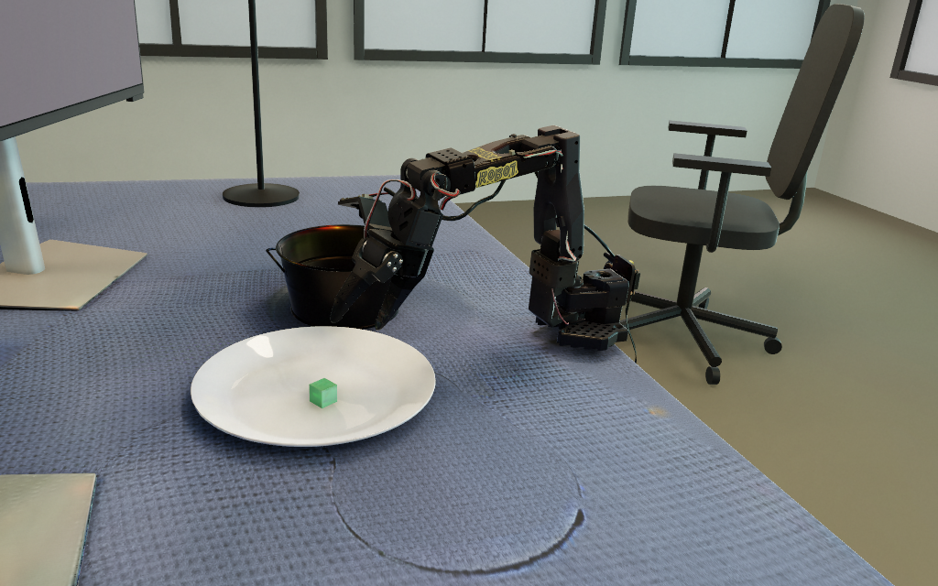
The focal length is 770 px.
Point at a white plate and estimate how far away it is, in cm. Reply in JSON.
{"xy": [385, 396], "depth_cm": 79.9}
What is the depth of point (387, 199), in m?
1.482
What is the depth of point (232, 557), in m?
0.576
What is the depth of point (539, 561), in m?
0.590
